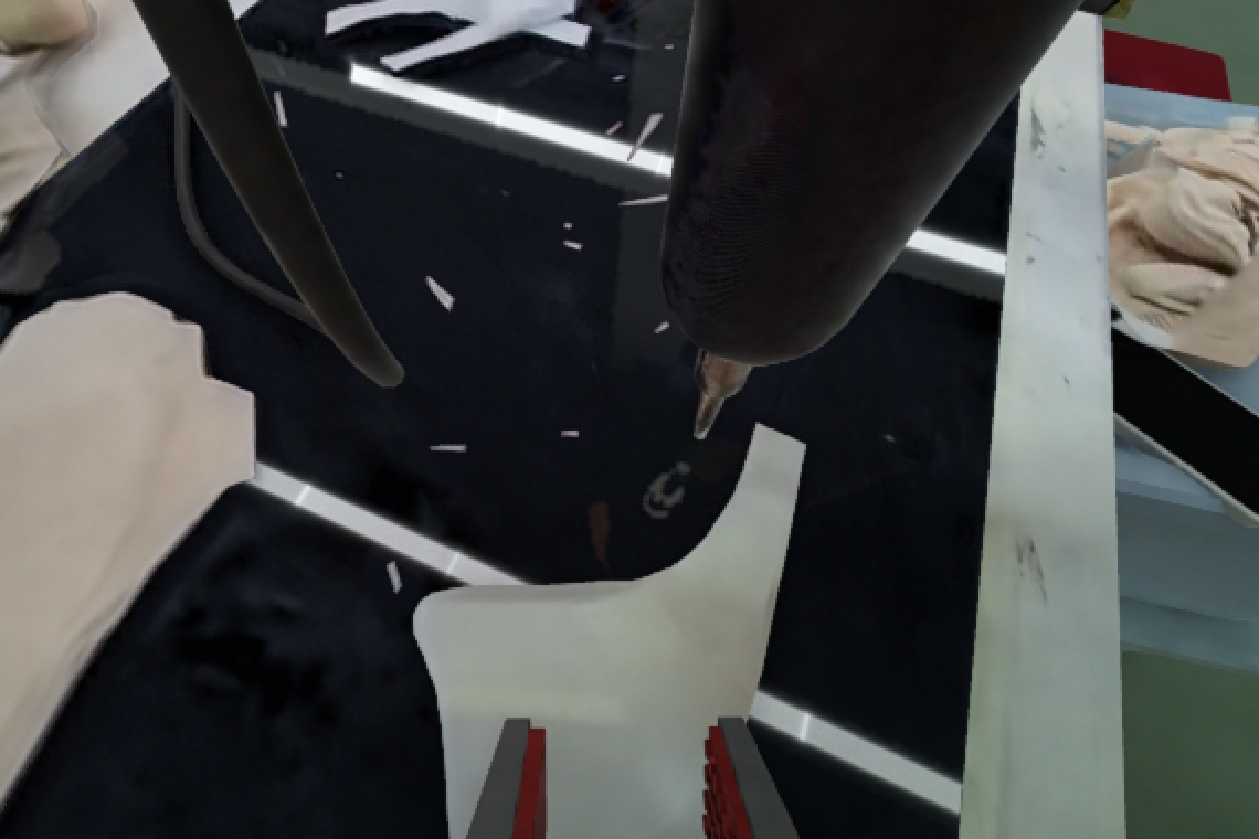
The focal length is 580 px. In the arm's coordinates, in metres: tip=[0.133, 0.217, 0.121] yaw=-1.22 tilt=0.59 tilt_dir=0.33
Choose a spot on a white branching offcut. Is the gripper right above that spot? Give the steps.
White branching offcut: pixel (495, 16)
Spot straight below the gripper: (612, 746)
Gap right in the picture ~ -0.057 m
Gap up in the picture ~ 0.324 m
Picture right, in the arm's axes = (cos(yaw), sin(yaw)) = (cos(-1.22), sin(-1.22)) = (0.344, -0.939)
Picture up, in the arm's axes = (-sin(yaw), cos(yaw)) = (0.939, 0.344)
Move = gap right * picture right + gap up * picture up = -0.057 * (0.344, -0.939) + 0.324 * (0.939, 0.344) = (0.285, 0.165) m
Target = tip + move = (0.133, 0.217) + (0.285, 0.165) = (0.418, 0.382) m
Length of the move = sqrt(0.285**2 + 0.165**2) = 0.329 m
Lined up (within 0.02 m)? 0.329 >= 0.02, so no
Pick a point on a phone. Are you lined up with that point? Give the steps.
Phone: pixel (1207, 425)
Spot straight below the gripper: (612, 746)
Gap right in the picture ~ 0.366 m
Gap up in the picture ~ 0.148 m
Picture right, in the arm's axes = (cos(yaw), sin(yaw)) = (cos(-1.22), sin(-1.22)) = (0.344, -0.939)
Picture up, in the arm's axes = (-sin(yaw), cos(yaw)) = (0.939, 0.344)
Move = gap right * picture right + gap up * picture up = 0.366 * (0.344, -0.939) + 0.148 * (0.939, 0.344) = (0.265, -0.293) m
Target = tip + move = (0.133, 0.217) + (0.265, -0.293) = (0.398, -0.076) m
Length of the move = sqrt(0.265**2 + (-0.293)**2) = 0.395 m
Lined up (within 0.02 m)? 0.395 >= 0.02, so no
